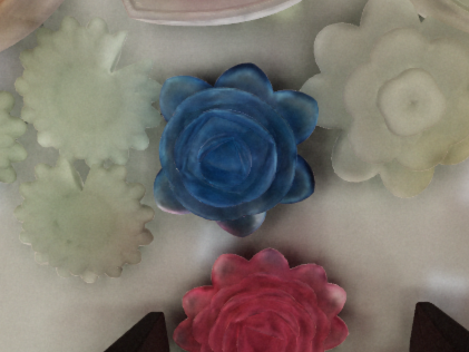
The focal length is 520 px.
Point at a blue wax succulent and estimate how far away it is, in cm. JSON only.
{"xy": [201, 153], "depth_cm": 8.9}
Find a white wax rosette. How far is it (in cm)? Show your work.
Pixel: (384, 111)
Endpoints: (347, 23), (451, 164)
Size in pixels = √((451 − 347)² + (164 − 23)²) = 175 px
Physical size ≈ 3.4 cm
Depth = focal length × physical size / size in pixels = 520 × 3.4 / 175 = 10.1 cm
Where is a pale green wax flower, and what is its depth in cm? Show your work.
Pixel: (71, 72)
Endpoints: (88, 23), (88, 164)
Size in pixels = 164 − 23 = 141 px
Physical size ≈ 2.7 cm
Depth = focal length × physical size / size in pixels = 520 × 2.7 / 141 = 10.0 cm
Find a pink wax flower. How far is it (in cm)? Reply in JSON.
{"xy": [261, 335], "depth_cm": 10.8}
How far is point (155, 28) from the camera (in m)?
0.101
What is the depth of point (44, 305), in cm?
11.8
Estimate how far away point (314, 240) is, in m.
0.114
